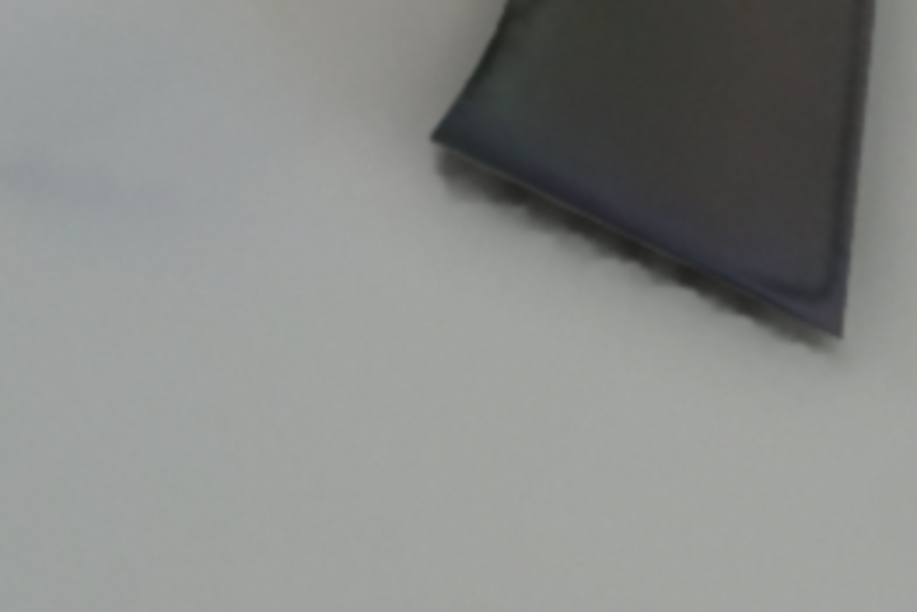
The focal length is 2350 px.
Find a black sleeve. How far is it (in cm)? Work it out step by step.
Location: (673, 50)
Opposite edges: (483, 52), (867, 91)
Apparent size = sqrt((867 - 483)^2 + (91 - 52)^2) = 386 px
Physical size: about 3.5 cm
Depth = focal length * physical size / apparent size = 2350 * 3.5 / 386 = 21.3 cm
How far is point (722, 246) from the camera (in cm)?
20.3
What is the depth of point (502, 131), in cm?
20.2
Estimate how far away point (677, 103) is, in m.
0.202
